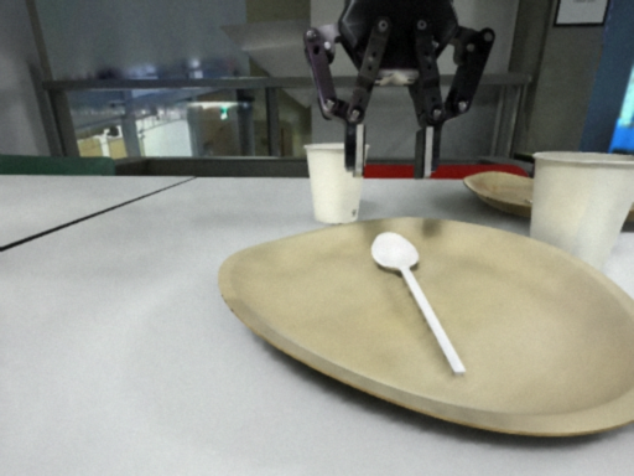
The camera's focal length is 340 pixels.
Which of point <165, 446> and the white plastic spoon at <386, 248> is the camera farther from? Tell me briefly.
The white plastic spoon at <386, 248> is the more distant one.
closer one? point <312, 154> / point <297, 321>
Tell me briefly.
Point <297, 321> sits closer.
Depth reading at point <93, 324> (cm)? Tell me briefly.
Roughly 20.9 centimeters.
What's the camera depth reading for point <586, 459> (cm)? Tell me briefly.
Looks like 12.4 centimeters.
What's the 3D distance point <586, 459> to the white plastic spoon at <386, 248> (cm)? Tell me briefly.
The distance is about 19.2 centimeters.
